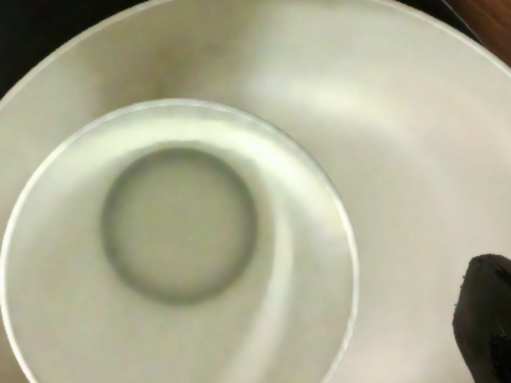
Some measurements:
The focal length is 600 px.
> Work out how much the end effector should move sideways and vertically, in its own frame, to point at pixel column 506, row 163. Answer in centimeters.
right 10.0 centimeters / down 3.1 centimeters
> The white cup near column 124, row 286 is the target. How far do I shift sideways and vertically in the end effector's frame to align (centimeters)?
left 2.1 centimeters / down 7.5 centimeters
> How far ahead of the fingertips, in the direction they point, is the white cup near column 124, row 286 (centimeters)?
7.5 centimeters
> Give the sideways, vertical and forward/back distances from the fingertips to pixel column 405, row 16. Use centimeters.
right 6.0 centimeters / up 1.6 centimeters / forward 8.8 centimeters
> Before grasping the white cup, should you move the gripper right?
no
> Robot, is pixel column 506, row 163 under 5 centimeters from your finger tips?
no
